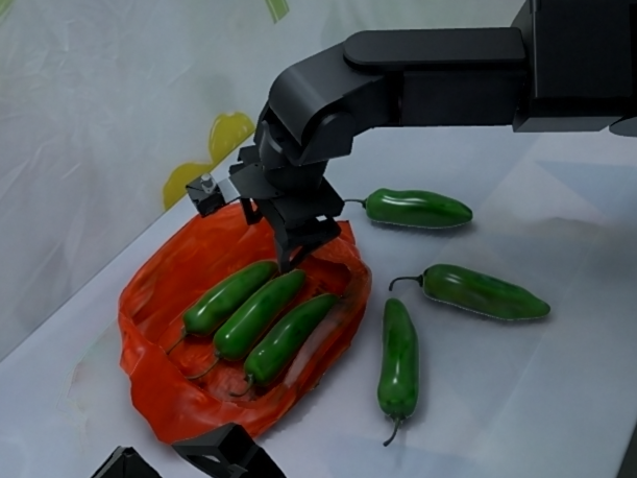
**Question:** Could you work out the distance between the green pepper at (x=230, y=347) and the spot at (x=167, y=219)?
A) 15.3 cm
B) 27.1 cm
**Answer:** B)

**Question:** Could you work out the distance between the spot at (x=86, y=439) and the spot at (x=83, y=44)?
A) 25.2 cm
B) 14.7 cm
C) 73.4 cm
D) 43.0 cm
**Answer:** D)

**Question:** Could you work out the distance between the spot at (x=199, y=101) and the spot at (x=105, y=379)?
A) 17.7 cm
B) 38.8 cm
C) 26.2 cm
**Answer:** B)

**Question:** Could you work out the distance between the spot at (x=64, y=348) and the spot at (x=376, y=328)?
A) 35.4 cm
B) 18.0 cm
**Answer:** A)

**Question:** depth of the spot at (x=64, y=348)
A) 30.9 cm
B) 71.9 cm
C) 47.1 cm
D) 20.3 cm
**Answer:** B)

**Question:** Check whether the distance from the camera to the green pepper at (x=230, y=347) is below 95 cm.
A) No
B) Yes
**Answer:** B)

**Question:** From this vantage point, how far off is the spot at (x=199, y=101)?
A) 156.9 cm
B) 85.9 cm
C) 47.1 cm
**Answer:** B)

**Question:** Depth of the spot at (x=376, y=328) from the viewer?
A) 67.4 cm
B) 95.1 cm
C) 134.2 cm
D) 47.8 cm
**Answer:** A)

